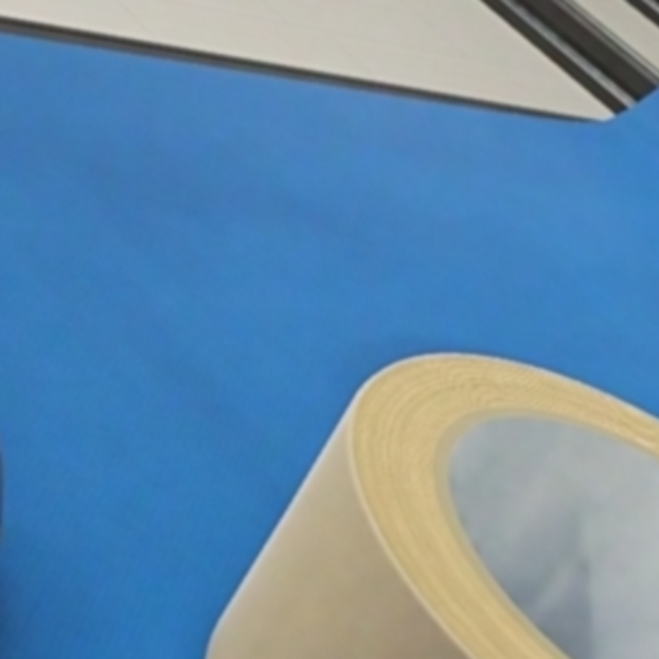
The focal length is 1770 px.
The spot at pixel [359, 104] has a depth from the camera of 0.54 m.
From the spot at pixel [230, 263] to the spot at pixel [157, 50] it is 0.12 m.
Looking at the spot at pixel [230, 263] and the spot at pixel [54, 556], the camera sits closer to the spot at pixel [54, 556].
The distance between the lens and the spot at pixel [509, 434] is 0.29 m.
From where the picture was taken, the spot at pixel [157, 50] is about 0.50 m away.
